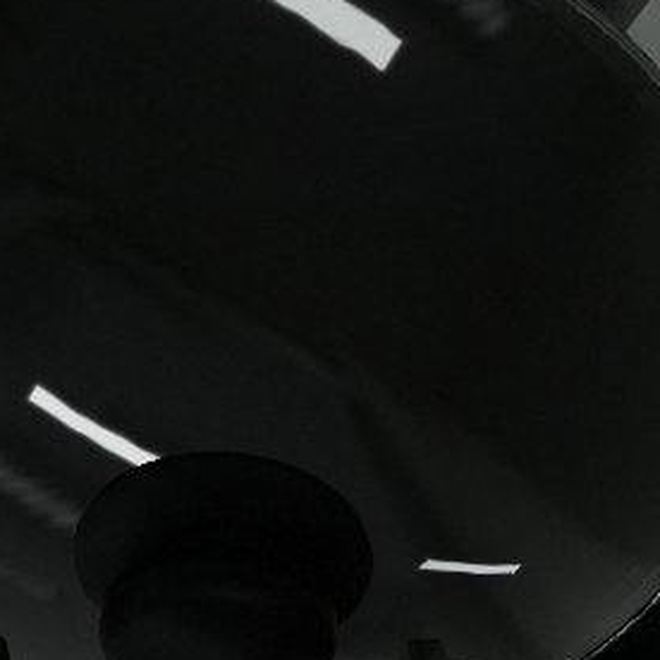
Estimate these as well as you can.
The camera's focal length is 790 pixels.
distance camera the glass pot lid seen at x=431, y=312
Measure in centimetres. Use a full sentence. Relative to the camera, the glass pot lid seen at x=431, y=312 sits at a depth of 12.9 centimetres.
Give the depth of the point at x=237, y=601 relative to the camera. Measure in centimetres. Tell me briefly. The point at x=237, y=601 sits 12.2 centimetres from the camera.
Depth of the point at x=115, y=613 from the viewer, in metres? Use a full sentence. From where the picture was taken, the point at x=115, y=613 is about 0.124 metres away.
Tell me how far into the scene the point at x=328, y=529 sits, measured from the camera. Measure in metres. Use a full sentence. In this image, the depth of the point at x=328, y=529 is roughly 0.142 metres.
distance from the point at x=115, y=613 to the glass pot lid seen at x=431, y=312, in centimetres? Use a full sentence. A string stretched from the point at x=115, y=613 to the glass pot lid seen at x=431, y=312 would measure 7.4 centimetres.
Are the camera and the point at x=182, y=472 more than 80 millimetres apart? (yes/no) Yes.
